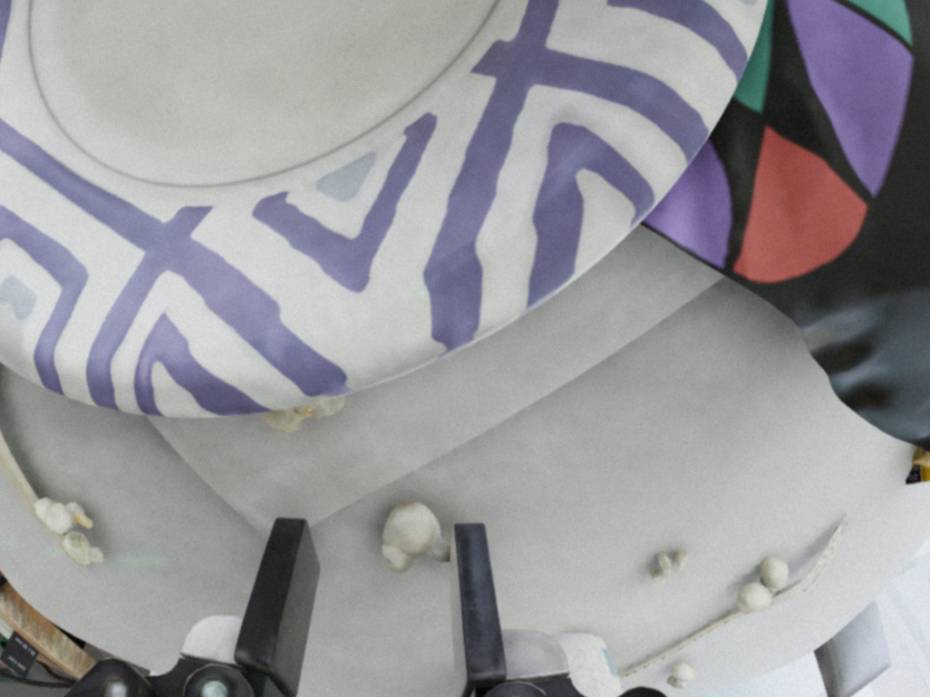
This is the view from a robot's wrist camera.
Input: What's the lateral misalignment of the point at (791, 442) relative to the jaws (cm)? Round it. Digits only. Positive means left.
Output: -13
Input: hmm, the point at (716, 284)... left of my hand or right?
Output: right
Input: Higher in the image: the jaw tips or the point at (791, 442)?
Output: the point at (791, 442)
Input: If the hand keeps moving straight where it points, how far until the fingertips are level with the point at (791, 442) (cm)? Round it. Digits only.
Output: 1
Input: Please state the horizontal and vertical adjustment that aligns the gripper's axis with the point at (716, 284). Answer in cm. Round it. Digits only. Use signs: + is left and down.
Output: (-7, -6)
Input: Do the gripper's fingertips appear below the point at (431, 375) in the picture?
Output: yes
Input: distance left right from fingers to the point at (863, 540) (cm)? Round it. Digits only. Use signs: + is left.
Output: -27
